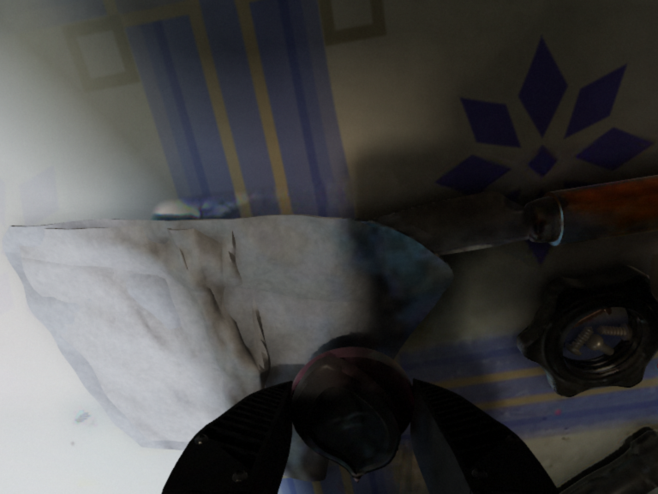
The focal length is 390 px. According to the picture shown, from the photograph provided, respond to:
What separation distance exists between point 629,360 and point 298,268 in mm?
166

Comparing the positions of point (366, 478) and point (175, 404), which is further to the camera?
point (366, 478)

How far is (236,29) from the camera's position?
15.0cm

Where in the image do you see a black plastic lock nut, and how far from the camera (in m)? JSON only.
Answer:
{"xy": [648, 325], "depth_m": 0.175}

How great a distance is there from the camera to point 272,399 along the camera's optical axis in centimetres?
14.3

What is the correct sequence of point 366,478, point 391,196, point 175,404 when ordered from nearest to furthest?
point 391,196
point 175,404
point 366,478

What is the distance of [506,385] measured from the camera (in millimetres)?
206

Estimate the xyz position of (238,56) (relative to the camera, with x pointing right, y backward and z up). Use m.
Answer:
(-0.035, -0.153, 0.075)

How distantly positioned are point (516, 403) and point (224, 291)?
0.167 m

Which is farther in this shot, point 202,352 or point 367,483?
point 367,483

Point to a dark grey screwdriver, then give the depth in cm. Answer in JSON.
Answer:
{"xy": [643, 474], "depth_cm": 20.1}

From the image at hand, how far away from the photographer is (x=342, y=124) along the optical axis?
6.34 inches

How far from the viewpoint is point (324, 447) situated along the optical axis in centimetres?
15.2

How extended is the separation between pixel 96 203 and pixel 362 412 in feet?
0.476

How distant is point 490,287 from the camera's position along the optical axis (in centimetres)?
18.6

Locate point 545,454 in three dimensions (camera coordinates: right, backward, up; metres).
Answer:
(0.126, -0.222, -0.120)

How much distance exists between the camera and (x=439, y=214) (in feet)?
0.532

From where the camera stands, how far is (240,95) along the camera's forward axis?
158mm

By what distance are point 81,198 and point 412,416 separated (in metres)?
0.170
